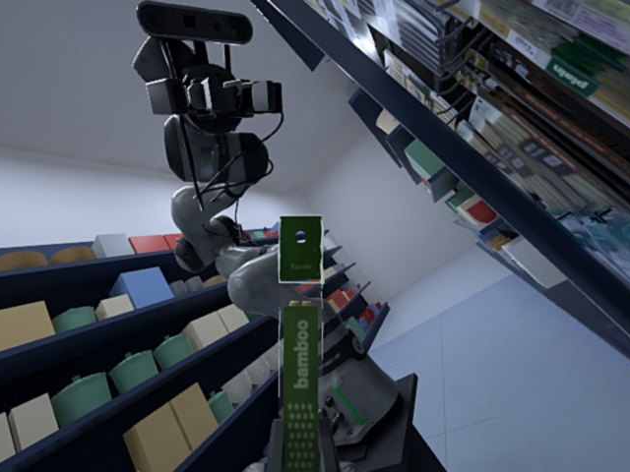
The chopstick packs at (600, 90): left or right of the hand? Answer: right
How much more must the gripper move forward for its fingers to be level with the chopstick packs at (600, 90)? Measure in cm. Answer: 4.5
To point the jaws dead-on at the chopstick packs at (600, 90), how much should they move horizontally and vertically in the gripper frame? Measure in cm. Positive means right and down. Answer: (24.6, -23.4)
